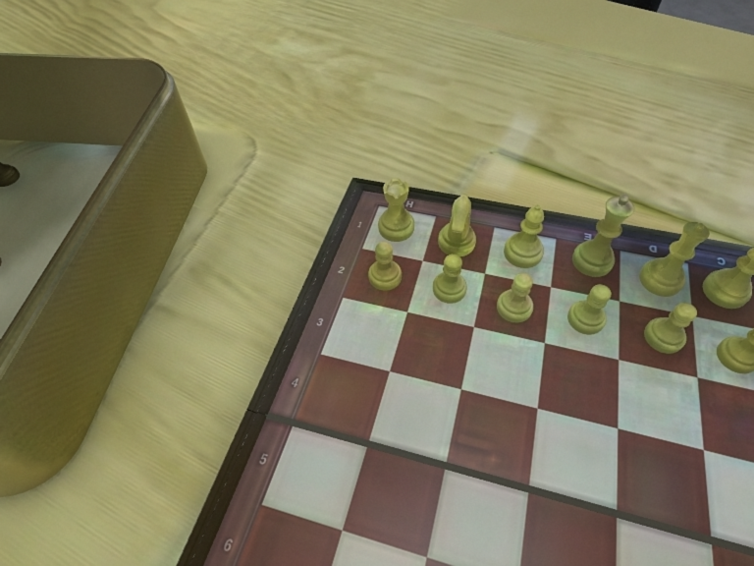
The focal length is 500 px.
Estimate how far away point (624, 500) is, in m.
0.149
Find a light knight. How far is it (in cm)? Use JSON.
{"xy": [459, 245], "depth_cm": 20.0}
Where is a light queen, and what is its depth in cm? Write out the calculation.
Pixel: (673, 281)
Edges: (648, 290), (708, 231)
Span in the image = sqrt((708 - 648)^2 + (290 - 231)^2) = 84 px
Actual span: about 3.1 cm
Depth = focal length * actual span / span in the image = 500 * 3.1 / 84 = 18.5 cm
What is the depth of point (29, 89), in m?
0.256
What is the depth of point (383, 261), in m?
0.186
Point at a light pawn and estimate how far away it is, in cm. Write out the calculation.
Pixel: (592, 319)
Edges: (583, 300), (605, 323)
Span in the image = sqrt((605 - 583)^2 + (323 - 300)^2) = 32 px
Actual span: about 1.1 cm
Depth = focal length * actual span / span in the image = 500 * 1.1 / 32 = 17.2 cm
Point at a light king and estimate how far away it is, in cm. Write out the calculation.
Pixel: (586, 261)
Edges: (583, 273), (631, 201)
Span in the image = sqrt((631 - 583)^2 + (273 - 201)^2) = 87 px
Actual span: about 3.4 cm
Depth = focal length * actual span / span in the image = 500 * 3.4 / 87 = 19.5 cm
